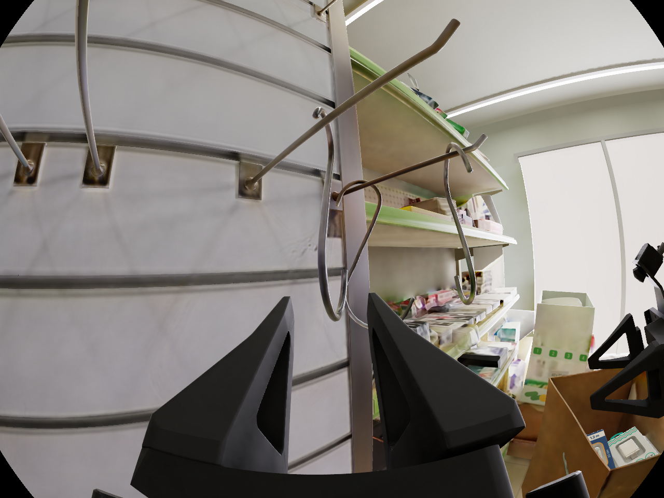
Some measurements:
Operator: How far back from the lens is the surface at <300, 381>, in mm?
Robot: approximately 233 mm
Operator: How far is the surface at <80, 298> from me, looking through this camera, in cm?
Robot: approximately 12.0 cm
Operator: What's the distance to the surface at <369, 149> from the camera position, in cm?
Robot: approximately 76.4 cm
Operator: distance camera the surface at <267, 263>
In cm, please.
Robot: approximately 22.5 cm
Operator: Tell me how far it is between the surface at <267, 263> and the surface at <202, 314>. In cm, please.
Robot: approximately 7.1 cm
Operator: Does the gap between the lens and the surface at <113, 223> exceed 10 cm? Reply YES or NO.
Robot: YES
